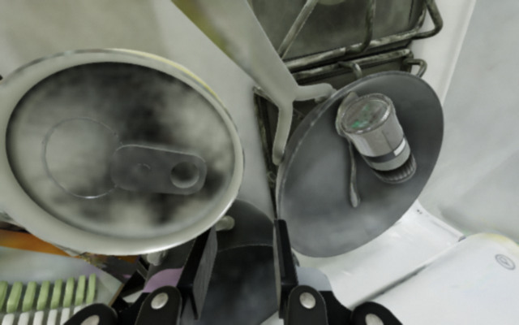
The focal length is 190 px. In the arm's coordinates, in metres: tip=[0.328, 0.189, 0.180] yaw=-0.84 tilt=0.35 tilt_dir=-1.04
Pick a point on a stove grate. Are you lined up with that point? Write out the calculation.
Stove grate: at (370, 25)
Going straight down, the gripper lands at: (215, 150)
Gap right in the picture ≈ 0.143 m
Gap up in the picture ≈ 0.116 m
Picture right, in the arm's axes = (cos(yaw), sin(yaw)) = (cos(-0.84), sin(-0.84)) = (0.667, -0.745)
Picture up, in the arm's axes = (-sin(yaw), cos(yaw)) = (0.745, 0.667)
Move = gap right · picture right + gap up · picture up = 0.143 · (0.667, -0.745) + 0.116 · (0.745, 0.667) = (0.182, -0.029) m
Goal = tip + move = (0.328, 0.189) + (0.182, -0.029) = (0.510, 0.160) m
Length of the move = √(0.182² + (-0.029)²) = 0.184 m
Lined up (within 0.02 m)? 0.184 ≥ 0.02, so no
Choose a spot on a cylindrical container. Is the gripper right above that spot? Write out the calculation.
Cylindrical container: at (373, 137)
Going straight down, the gripper lands at: (215, 150)
Gap right in the picture ≈ 0.124 m
Gap up in the picture ≈ 0.029 m
Picture right, in the arm's axes = (cos(yaw), sin(yaw)) = (cos(-0.84), sin(-0.84)) = (0.667, -0.745)
Picture up, in the arm's axes = (-sin(yaw), cos(yaw)) = (0.745, 0.667)
Move = gap right · picture right + gap up · picture up = 0.124 · (0.667, -0.745) + 0.029 · (0.745, 0.667) = (0.104, -0.073) m
Goal = tip + move = (0.328, 0.189) + (0.104, -0.073) = (0.432, 0.116) m
Length of the move = √(0.104² + (-0.073)²) = 0.127 m
Lined up (within 0.02 m)? 0.127 ≥ 0.02, so no
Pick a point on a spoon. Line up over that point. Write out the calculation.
Spoon: at (355, 199)
Going straight down, the gripper lands at: (215, 150)
Gap right in the picture ≈ 0.175 m
Gap up in the picture ≈ -0.079 m
Picture right, in the arm's axes = (cos(yaw), sin(yaw)) = (cos(-0.84), sin(-0.84)) = (0.667, -0.745)
Picture up, in the arm's axes = (-sin(yaw), cos(yaw)) = (0.745, 0.667)
Move = gap right · picture right + gap up · picture up = 0.175 · (0.667, -0.745) + (-0.079) · (0.745, 0.667) = (0.058, -0.183) m
Goal = tip + move = (0.328, 0.189) + (0.058, -0.183) = (0.386, 0.006) m
Length of the move = √(0.058² + (-0.183)²) = 0.192 m
Lined up already (within 0.02 m)? 0.192 ≥ 0.02, so no
